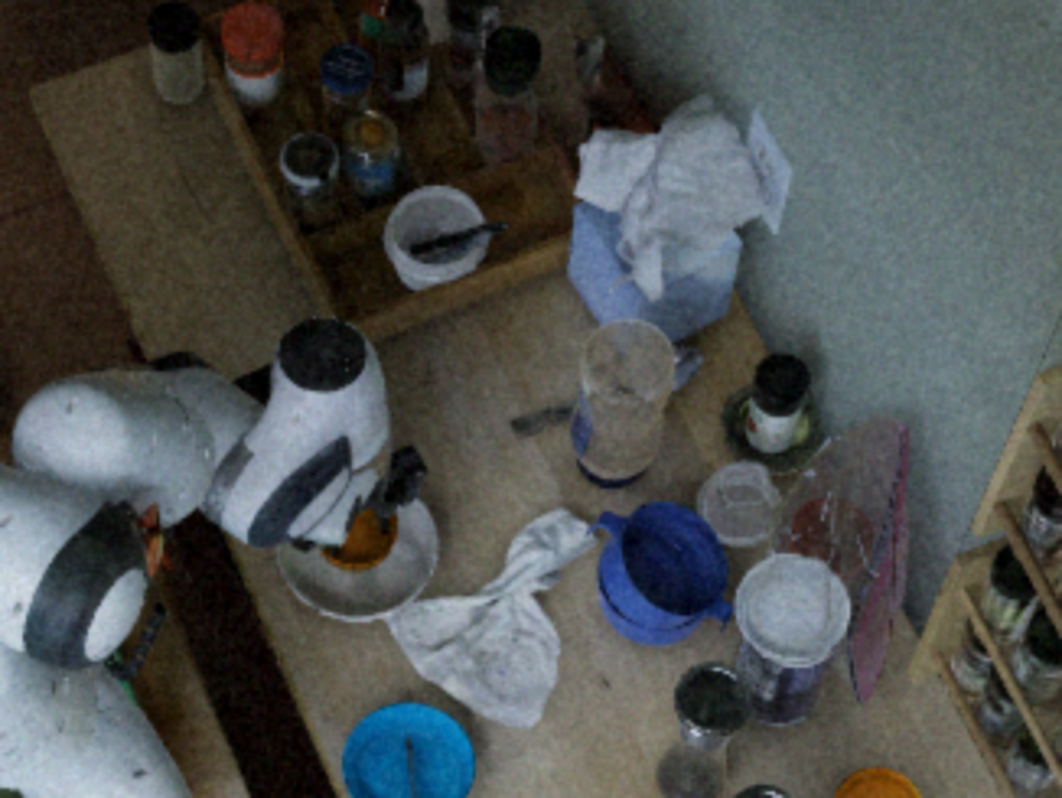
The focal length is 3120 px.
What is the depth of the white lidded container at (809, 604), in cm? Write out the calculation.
Physical span ~ 7.9 cm
Opposite edges: (746, 602), (840, 602)
Span in the image = 840 - 746 = 94 px
Distance = focal length * physical span / span in the image = 3120 * 7.9 / 94 = 262.2 cm
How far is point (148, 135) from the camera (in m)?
2.98
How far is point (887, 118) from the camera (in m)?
2.41
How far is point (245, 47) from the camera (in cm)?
286.5
